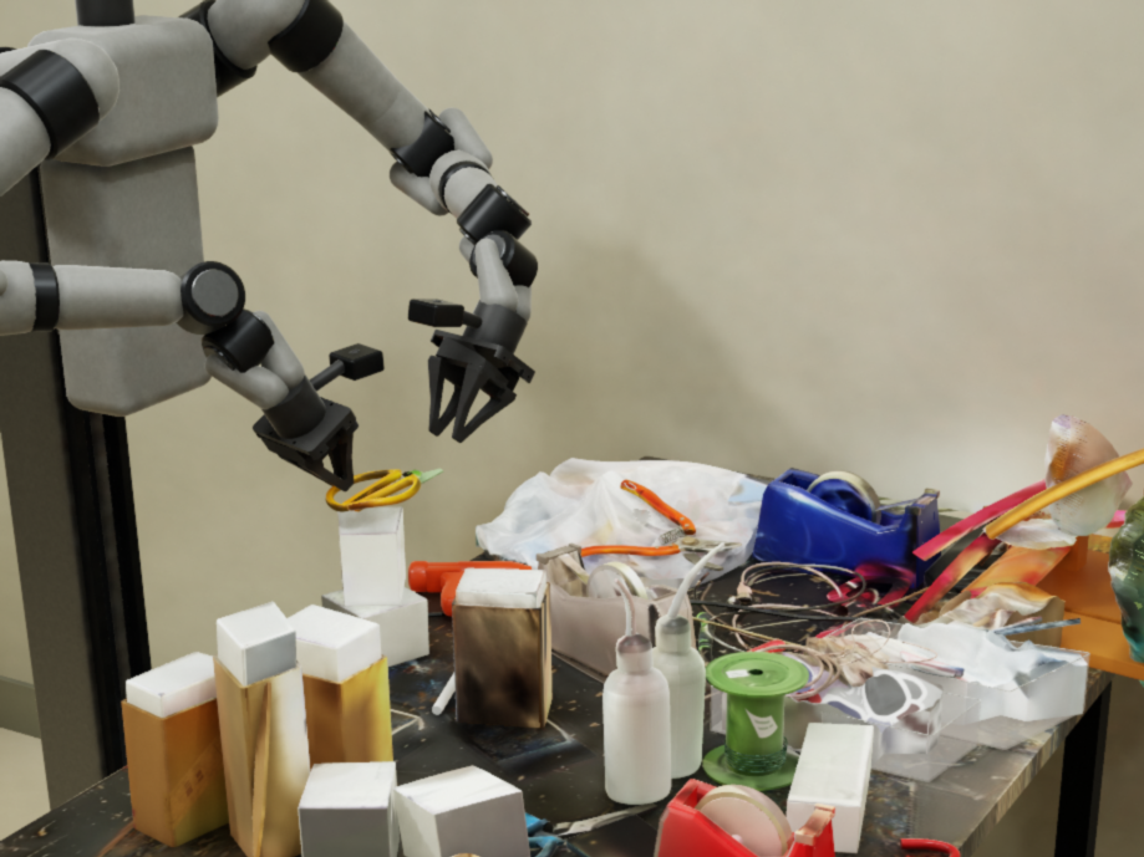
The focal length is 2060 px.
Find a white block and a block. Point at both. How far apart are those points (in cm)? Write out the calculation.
White block: pixel (428, 812), depth ~ 172.2 cm
Block: pixel (263, 657), depth ~ 171.3 cm
Offset across the image ~ 18.9 cm
Depth offset = 172.2 - 171.3 = 0.9 cm
Distance = sqrt(offset across the image**2 + depth offset**2) = sqrt(18.9**2 + 0.9**2) = 18.9 cm
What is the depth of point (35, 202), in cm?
226.1
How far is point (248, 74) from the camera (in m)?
2.32
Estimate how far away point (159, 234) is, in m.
2.26
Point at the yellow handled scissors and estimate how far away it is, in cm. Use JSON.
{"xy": [375, 498], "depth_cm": 212.6}
